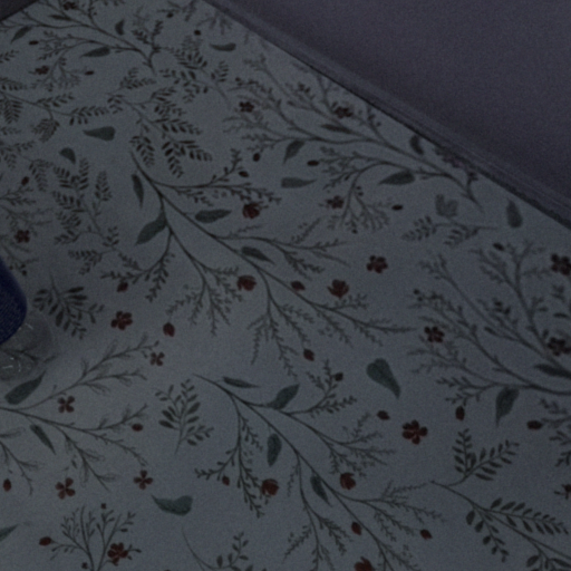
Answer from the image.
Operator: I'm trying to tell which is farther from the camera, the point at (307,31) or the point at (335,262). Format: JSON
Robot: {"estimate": "point at (307,31)"}
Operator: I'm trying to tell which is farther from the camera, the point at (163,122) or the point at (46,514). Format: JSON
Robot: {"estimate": "point at (163,122)"}
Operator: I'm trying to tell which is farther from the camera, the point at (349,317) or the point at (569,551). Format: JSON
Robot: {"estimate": "point at (349,317)"}
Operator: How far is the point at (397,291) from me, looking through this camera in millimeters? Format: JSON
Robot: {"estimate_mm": 461}
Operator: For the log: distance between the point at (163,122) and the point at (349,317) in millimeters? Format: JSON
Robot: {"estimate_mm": 270}
